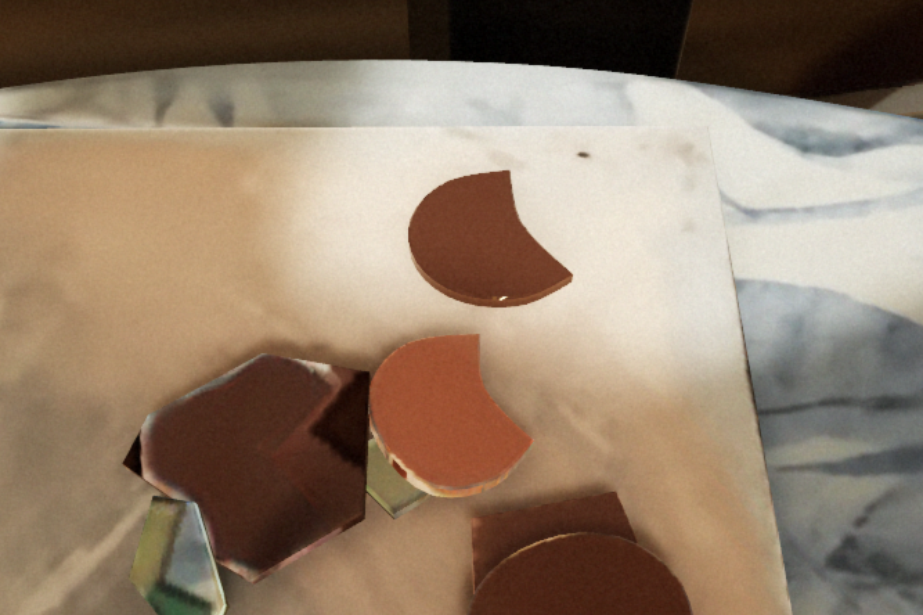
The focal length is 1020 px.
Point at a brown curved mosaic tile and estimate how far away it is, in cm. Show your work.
Pixel: (497, 255)
Edges: (426, 282), (523, 223)
Apparent size = √((523 − 426)² + (282 − 223)²) = 114 px
Real size ≈ 3.2 cm
Depth = focal length × real size ÷ apparent size = 1020 × 3.2 ÷ 114 = 28.6 cm
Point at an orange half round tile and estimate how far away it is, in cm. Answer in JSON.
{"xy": [471, 442], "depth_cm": 24.1}
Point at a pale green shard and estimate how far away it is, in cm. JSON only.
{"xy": [404, 500], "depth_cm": 23.6}
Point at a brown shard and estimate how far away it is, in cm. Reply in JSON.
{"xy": [280, 474], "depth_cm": 23.9}
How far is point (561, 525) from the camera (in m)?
0.230
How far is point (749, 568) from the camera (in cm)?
22.6
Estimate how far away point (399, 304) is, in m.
0.273
